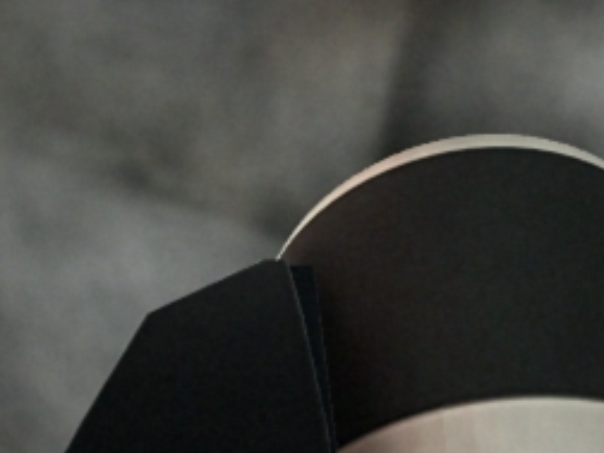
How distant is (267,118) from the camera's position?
0.299 feet

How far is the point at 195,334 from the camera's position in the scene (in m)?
0.065

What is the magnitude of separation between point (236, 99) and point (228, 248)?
0.045 ft

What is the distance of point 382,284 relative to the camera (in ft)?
0.228

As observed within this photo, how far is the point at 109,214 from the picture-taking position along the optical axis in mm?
95

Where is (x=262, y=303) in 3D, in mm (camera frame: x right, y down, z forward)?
(-2, 4, 68)

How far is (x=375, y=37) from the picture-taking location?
0.288ft

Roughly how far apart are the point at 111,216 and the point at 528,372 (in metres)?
0.044

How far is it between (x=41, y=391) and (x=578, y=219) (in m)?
0.053

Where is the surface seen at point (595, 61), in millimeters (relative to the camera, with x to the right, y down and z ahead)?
(22, -13, 89)

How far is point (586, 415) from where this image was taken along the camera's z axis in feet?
0.196

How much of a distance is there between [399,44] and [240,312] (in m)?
0.030

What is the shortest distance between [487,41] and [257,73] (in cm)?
1.8

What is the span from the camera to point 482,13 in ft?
0.285

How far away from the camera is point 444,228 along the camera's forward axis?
0.071m

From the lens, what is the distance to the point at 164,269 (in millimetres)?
98

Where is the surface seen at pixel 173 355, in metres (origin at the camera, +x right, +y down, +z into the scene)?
(-0.007, 0.007, 0.063)
